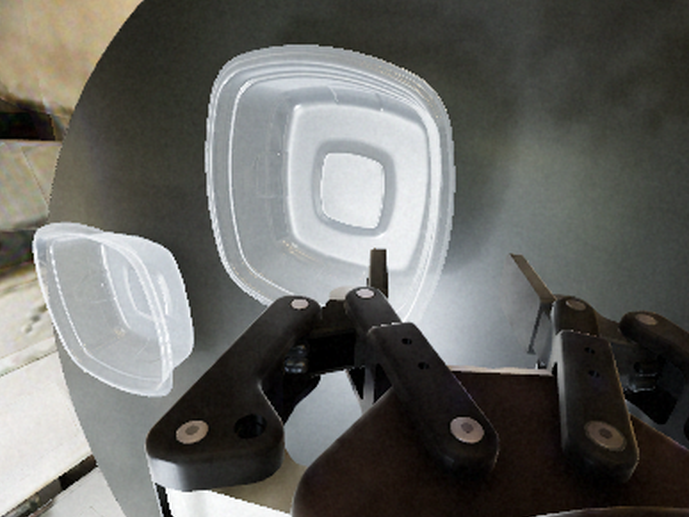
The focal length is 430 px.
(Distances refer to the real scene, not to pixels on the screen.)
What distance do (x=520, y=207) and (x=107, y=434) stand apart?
658 millimetres

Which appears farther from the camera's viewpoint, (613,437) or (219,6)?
(219,6)

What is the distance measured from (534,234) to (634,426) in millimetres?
203

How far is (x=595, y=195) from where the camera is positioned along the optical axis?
0.243 meters

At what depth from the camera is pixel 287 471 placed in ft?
0.263

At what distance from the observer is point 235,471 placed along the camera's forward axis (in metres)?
0.076

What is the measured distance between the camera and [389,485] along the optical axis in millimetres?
70

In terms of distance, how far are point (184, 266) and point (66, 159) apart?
17.4cm

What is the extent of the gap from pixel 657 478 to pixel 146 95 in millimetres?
435

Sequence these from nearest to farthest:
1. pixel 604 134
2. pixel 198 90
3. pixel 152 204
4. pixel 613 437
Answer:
pixel 613 437 < pixel 604 134 < pixel 198 90 < pixel 152 204

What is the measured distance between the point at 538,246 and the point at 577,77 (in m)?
0.101

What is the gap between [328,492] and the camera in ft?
0.227

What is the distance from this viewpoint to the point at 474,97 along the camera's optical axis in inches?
10.27

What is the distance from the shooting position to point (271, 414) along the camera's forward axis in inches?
3.26

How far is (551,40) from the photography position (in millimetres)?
232

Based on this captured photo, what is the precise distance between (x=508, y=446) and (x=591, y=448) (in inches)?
0.57

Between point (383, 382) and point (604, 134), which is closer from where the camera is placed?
point (383, 382)

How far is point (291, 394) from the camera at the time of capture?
0.120 metres

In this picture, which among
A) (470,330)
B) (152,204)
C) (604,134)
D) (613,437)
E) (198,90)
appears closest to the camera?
(613,437)

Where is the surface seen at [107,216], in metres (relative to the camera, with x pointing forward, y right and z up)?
(0.479, -0.247, 0.043)

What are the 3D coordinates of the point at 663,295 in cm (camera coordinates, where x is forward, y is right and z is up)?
(24.0, 19.3, -2.2)

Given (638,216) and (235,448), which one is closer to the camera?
(235,448)

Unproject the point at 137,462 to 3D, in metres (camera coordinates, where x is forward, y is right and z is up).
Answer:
(0.633, -0.291, -0.293)
